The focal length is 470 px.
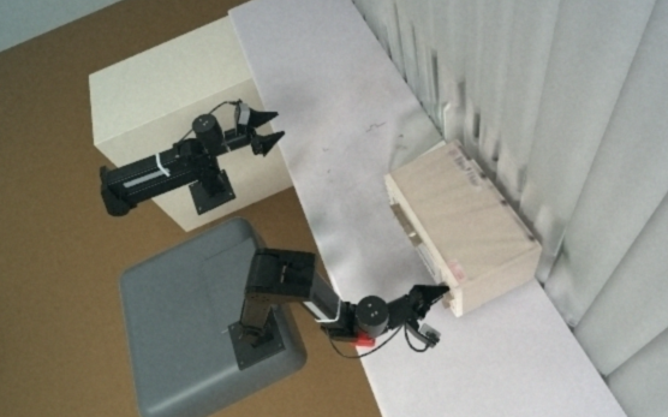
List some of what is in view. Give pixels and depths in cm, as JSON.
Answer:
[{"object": "beige rectangular box", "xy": [478, 254], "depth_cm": 100.2}]

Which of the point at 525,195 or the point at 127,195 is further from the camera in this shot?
the point at 127,195

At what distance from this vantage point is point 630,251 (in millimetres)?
714

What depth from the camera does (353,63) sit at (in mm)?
1705

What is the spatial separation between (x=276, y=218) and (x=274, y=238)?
11.5 centimetres

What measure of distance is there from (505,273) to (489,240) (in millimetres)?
78

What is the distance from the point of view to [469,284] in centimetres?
97.6

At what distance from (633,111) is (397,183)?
0.62 metres

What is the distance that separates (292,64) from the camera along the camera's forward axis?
177.9 cm

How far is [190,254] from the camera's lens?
1.50 m

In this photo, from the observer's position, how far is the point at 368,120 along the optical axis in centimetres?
154.6

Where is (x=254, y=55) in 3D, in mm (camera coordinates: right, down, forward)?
(-312, -598, 1857)

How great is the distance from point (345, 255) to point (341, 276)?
0.214 ft

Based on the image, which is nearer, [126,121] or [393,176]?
[393,176]

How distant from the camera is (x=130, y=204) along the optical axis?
4.349ft

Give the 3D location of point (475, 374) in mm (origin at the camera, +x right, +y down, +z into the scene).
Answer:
(329, 386, 1069)

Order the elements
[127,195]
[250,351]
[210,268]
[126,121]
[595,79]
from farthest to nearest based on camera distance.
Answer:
[126,121], [210,268], [127,195], [250,351], [595,79]

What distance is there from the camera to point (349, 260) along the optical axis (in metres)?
1.30
